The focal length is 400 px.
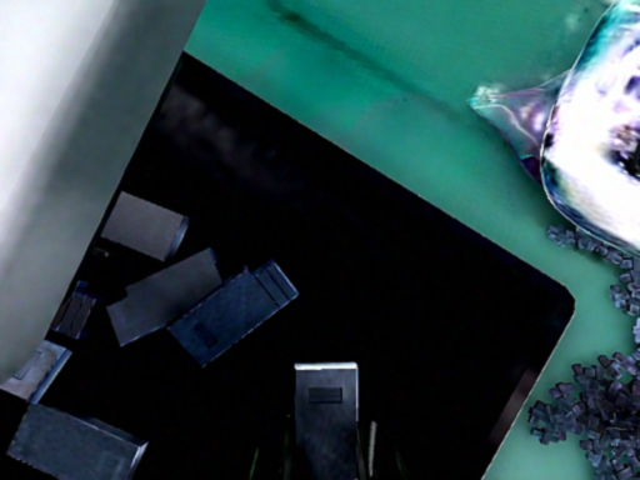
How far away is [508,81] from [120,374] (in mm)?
189

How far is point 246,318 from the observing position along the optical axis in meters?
0.138

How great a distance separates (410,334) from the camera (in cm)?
14.2

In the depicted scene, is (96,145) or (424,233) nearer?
(96,145)

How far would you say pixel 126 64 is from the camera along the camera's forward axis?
0.027 m

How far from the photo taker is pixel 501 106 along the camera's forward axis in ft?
0.509

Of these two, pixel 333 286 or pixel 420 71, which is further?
pixel 420 71

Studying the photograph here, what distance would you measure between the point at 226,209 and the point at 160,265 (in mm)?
32

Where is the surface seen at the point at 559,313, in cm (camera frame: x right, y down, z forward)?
(7.9, 2.4, 13.1)

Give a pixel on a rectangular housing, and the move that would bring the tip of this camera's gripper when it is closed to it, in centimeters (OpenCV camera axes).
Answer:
(215, 325), offset (-3.7, -2.7, 0.9)

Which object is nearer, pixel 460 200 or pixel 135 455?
pixel 135 455

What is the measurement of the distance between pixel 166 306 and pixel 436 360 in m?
0.097

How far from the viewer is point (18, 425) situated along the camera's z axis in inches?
5.53

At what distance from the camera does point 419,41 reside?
170mm

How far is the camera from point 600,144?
4.88 inches

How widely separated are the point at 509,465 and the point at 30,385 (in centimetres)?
16.4

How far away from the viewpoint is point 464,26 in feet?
0.560

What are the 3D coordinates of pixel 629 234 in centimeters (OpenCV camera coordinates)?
(9.4, -0.2, 12.1)
